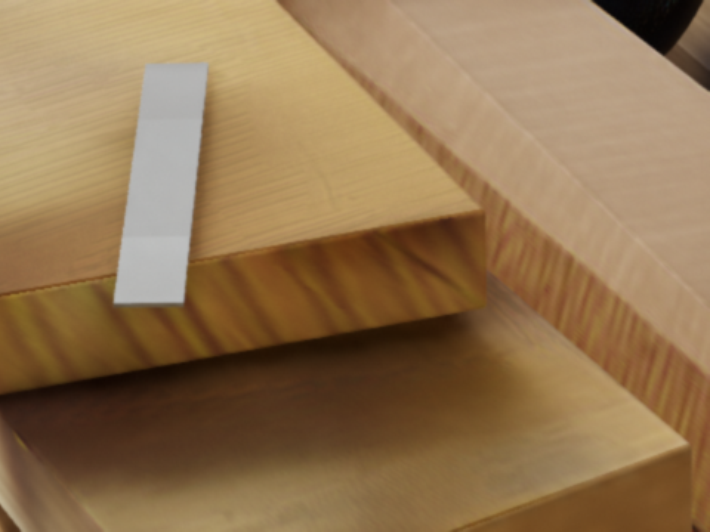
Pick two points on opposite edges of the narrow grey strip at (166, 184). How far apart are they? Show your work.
Real size ≈ 2.3 cm
Edges: (130, 181), (195, 188)
Size in the image = sqrt((195 - 130)^2 + (188 - 181)^2) = 65 px
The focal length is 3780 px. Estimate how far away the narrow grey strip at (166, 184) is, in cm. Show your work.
Depth = focal length * real size / size in the image = 3780 * 2.3 / 65 = 133.8 cm
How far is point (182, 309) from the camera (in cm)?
124.6
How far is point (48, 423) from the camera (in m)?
1.24
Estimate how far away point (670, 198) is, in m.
1.87
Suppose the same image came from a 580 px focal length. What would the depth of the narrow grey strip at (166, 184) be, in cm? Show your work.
Depth = focal length * real size / size in the image = 580 * 2.3 / 65 = 20.5 cm
